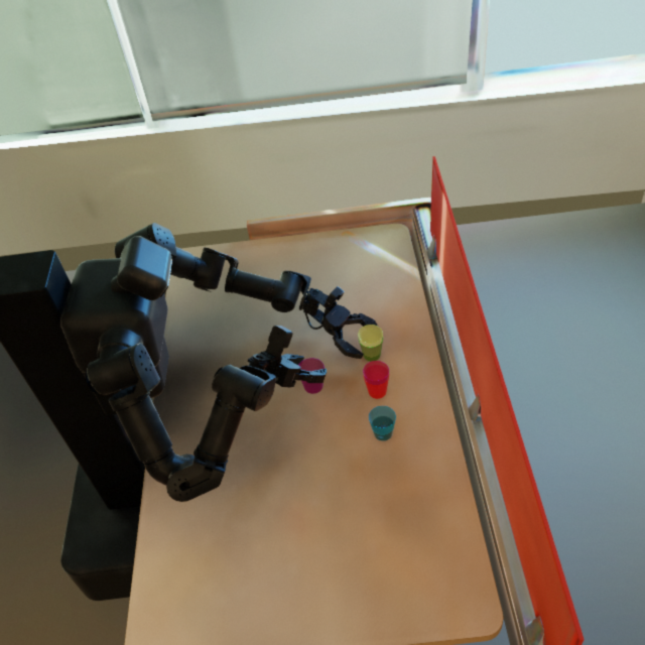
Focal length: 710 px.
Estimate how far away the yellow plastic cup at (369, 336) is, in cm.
227.8
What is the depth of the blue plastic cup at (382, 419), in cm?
198.8
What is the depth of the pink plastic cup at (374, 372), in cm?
216.0
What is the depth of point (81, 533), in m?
2.361
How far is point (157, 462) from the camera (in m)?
1.674
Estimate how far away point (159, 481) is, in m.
1.691
